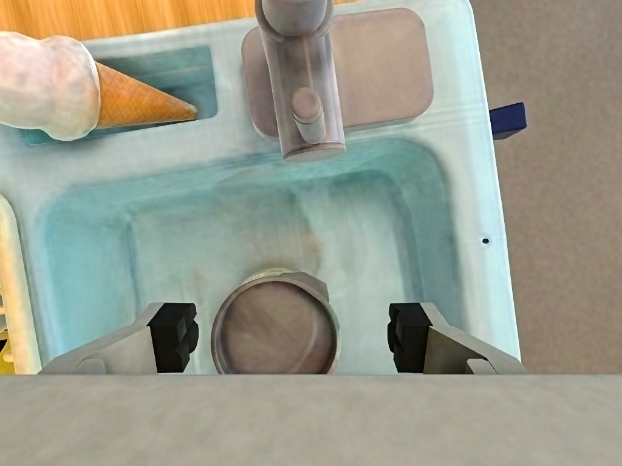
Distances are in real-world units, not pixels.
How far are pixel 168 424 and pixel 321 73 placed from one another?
111mm

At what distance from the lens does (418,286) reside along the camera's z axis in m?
0.229

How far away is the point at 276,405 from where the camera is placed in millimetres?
64

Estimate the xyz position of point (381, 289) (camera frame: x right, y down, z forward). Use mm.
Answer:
(48, 38, 231)

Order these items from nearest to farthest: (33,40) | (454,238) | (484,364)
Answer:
(484,364) < (33,40) < (454,238)

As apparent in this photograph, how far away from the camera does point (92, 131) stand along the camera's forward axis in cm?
20.1

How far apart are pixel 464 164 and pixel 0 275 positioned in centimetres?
22.7

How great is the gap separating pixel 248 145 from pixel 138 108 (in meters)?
0.055

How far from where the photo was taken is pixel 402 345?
4.24 inches

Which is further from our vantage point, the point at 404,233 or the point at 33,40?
the point at 404,233

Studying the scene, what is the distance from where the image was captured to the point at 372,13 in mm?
158

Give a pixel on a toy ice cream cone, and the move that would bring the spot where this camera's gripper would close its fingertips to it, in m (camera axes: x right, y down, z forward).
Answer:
(99, 96), offset (-0.085, -0.090, 0.022)

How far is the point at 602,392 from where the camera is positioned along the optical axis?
6.6cm

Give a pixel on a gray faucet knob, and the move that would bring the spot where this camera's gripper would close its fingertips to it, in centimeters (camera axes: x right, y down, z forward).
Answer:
[305,116], offset (0.5, -6.1, -3.8)

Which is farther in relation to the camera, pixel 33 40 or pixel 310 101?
pixel 33 40

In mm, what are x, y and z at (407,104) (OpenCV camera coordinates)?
(46, -61, 161)

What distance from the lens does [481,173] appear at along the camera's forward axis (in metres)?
0.176

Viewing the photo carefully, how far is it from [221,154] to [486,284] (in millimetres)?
151

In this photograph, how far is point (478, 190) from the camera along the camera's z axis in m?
0.176
